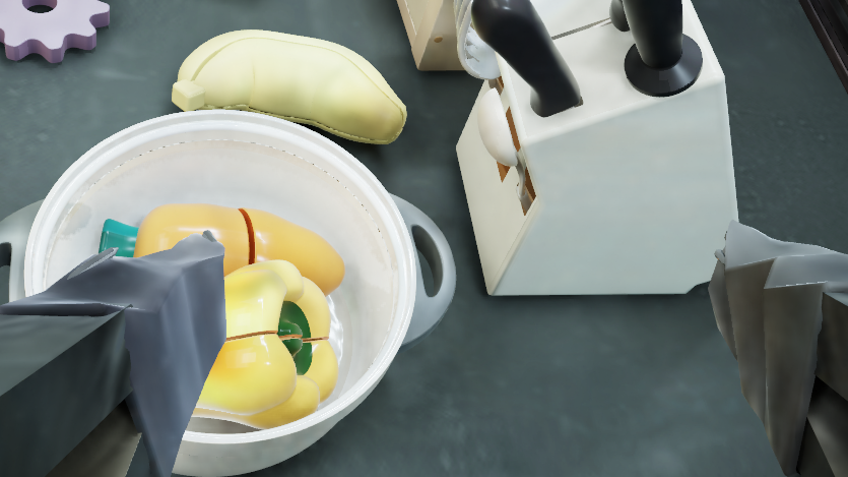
Measured from the fingertips, the toy knife at 501,17 is 13.1cm away.
With respect to the gripper tips, the lateral displacement of the purple gear at 75,14 is 15.9cm to the left.
Along where the gripper points, the separation between its tips and the yellow banana at 273,64 is 23.7cm.
The distance separating the toy sharpening steel at 651,74 from the fingertips is 16.7cm.
Moving straight along its axis, the tool tip reaches the level of the purple gear at 75,14 after 26.3cm.
The off-center distance of the yellow banana at 273,64 from the gripper centerline is 7.3cm to the left.
